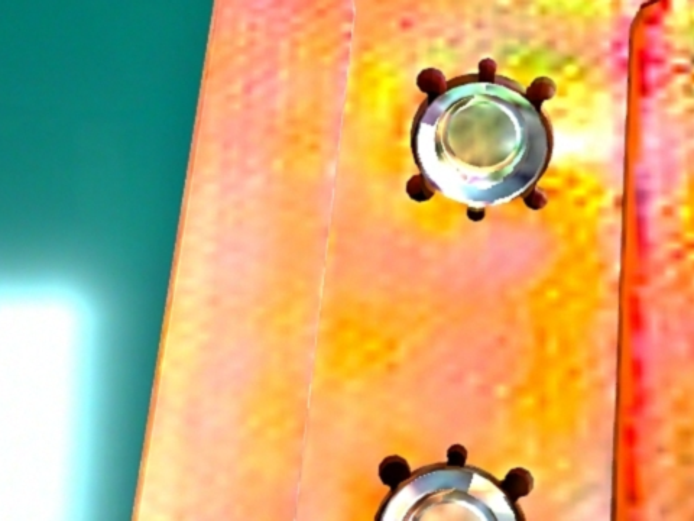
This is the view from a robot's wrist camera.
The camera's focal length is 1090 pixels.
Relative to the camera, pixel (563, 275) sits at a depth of 4.2 in.
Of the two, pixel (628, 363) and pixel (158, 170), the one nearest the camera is pixel (628, 363).
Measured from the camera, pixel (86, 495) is 5.4 in away.
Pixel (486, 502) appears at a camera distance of 4.0 in.
